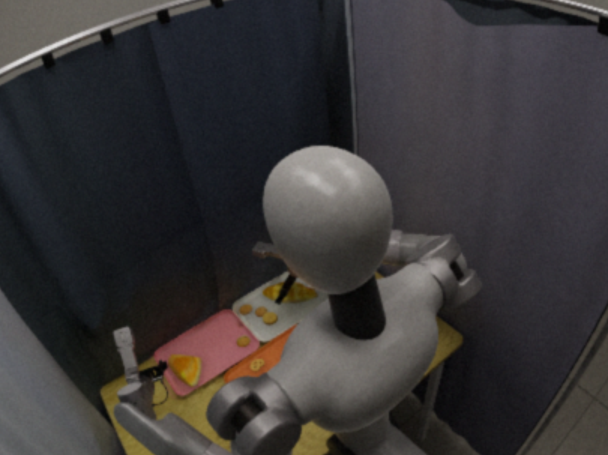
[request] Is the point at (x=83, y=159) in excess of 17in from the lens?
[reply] Yep
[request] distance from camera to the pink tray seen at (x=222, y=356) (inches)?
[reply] That's 50.4in.
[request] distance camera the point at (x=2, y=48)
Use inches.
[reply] Roughly 61.9in from the viewpoint.
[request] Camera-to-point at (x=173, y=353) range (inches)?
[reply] It's about 51.5in away.
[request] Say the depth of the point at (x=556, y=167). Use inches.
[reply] Depth: 30.2in.
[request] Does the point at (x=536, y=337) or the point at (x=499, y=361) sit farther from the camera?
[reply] The point at (x=499, y=361) is more distant.
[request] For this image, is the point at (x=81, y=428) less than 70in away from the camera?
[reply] Yep
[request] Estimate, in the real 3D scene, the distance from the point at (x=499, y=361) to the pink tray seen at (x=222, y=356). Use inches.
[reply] About 33.2in.
